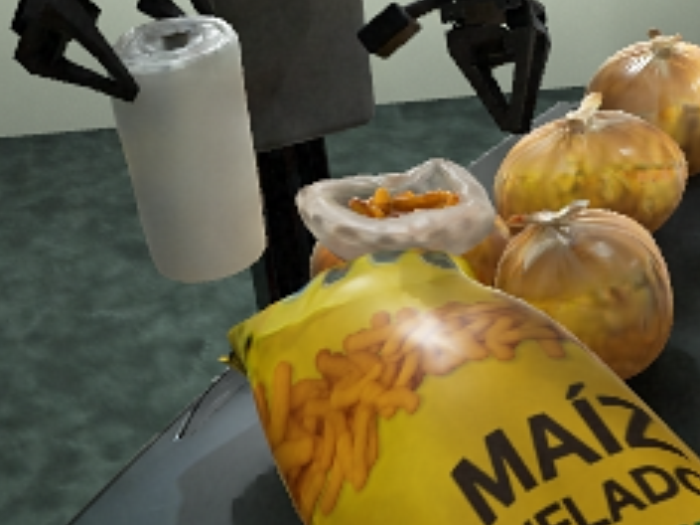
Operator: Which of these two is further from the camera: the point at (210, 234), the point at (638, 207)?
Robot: the point at (638, 207)
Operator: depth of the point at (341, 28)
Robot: 190 cm
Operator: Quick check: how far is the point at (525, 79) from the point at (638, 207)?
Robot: 20 cm
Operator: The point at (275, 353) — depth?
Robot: 122 cm
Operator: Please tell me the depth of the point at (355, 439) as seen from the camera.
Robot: 113 cm
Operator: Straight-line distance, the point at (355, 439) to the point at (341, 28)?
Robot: 86 cm
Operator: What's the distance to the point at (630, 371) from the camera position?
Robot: 127 cm
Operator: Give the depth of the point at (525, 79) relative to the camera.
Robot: 130 cm
